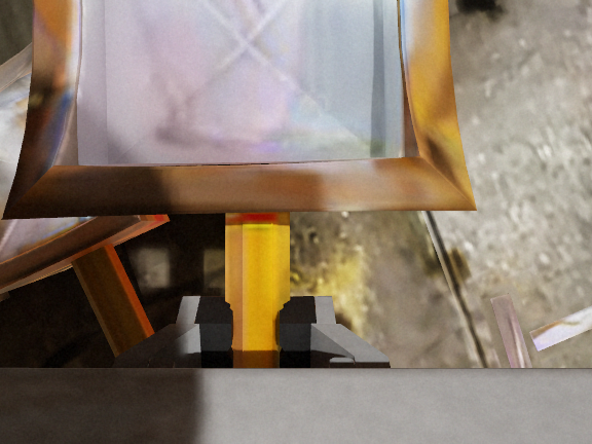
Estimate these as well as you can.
**Can you estimate how far the small flat strip at pixel column 504, row 320 is from point column 362, row 183 (mm)? Answer in JSON.**
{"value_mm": 296}

**Can you estimate how far point column 467, row 422 is from point column 489, row 426 (mm)? Answer in JSON.**
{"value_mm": 4}

**Can you estimate how far point column 313, row 343 is from point column 271, row 186 (mm)? Answer in JSON.**
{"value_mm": 51}

**Can you estimate how far point column 97, row 28 is from point column 548, row 432 (mm)? Answer in JSON.**
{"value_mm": 124}

**Give me the range from the camera to the small flat strip at pixel column 504, row 320. I need it in mm. Answer in JSON.**
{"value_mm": 404}

